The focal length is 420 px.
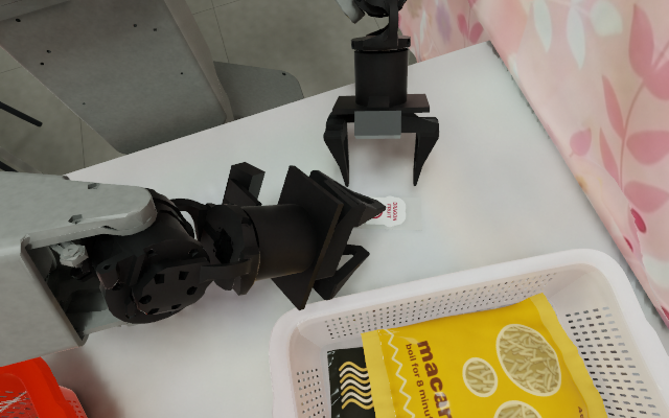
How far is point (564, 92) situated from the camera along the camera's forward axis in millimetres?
500

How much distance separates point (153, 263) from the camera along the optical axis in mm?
238

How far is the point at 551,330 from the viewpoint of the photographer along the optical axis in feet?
1.464

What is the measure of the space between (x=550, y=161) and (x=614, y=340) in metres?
0.250

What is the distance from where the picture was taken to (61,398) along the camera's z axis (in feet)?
1.360

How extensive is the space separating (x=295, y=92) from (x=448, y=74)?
1.897 feet

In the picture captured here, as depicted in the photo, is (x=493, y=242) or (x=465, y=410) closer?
(x=465, y=410)

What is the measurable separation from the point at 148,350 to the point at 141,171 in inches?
10.06

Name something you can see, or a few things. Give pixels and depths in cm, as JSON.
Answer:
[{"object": "clear rectangular sheet", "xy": [417, 225], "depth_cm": 54.9}]

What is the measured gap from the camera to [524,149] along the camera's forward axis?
578mm

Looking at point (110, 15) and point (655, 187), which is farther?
point (110, 15)

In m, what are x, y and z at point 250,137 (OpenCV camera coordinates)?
(-0.125, -0.106, 0.625)

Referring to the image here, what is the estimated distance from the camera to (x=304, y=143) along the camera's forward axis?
2.009 feet

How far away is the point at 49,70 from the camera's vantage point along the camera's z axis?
0.501 metres

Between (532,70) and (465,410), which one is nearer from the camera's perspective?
(465,410)

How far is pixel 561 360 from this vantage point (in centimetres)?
43.8

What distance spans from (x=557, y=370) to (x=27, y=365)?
533mm

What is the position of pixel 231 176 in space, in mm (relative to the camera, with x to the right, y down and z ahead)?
(-96, -31, 393)
